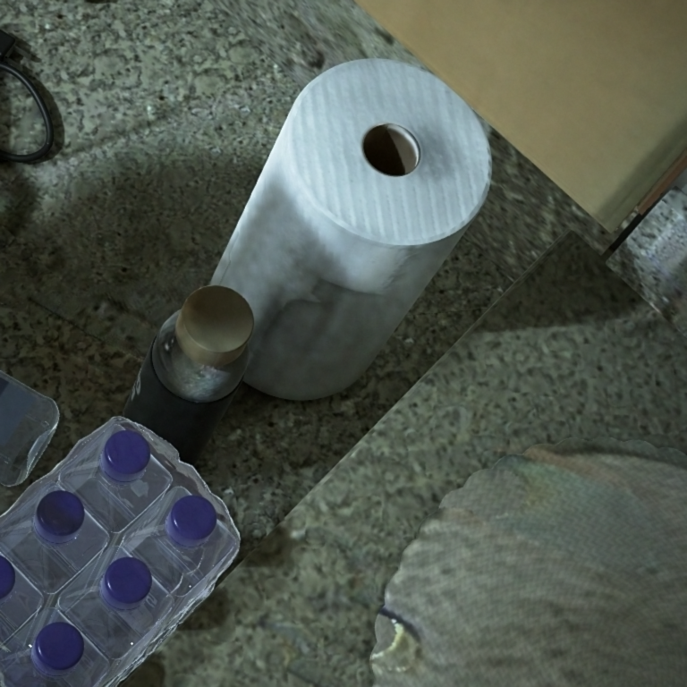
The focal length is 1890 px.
Estimate depth: the black power cord at pixel (10, 45). Answer in a sentence.
Answer:
The estimated depth of the black power cord at pixel (10, 45) from the camera is 1.53 m.
Estimate depth: the white paper towel roll at pixel (336, 227). Answer in a sentence.
Answer:
The estimated depth of the white paper towel roll at pixel (336, 227) from the camera is 1.24 m.
Estimate depth: the surface at (104, 5). Answer in a sentence.
Answer:
The estimated depth of the surface at (104, 5) from the camera is 1.59 m.
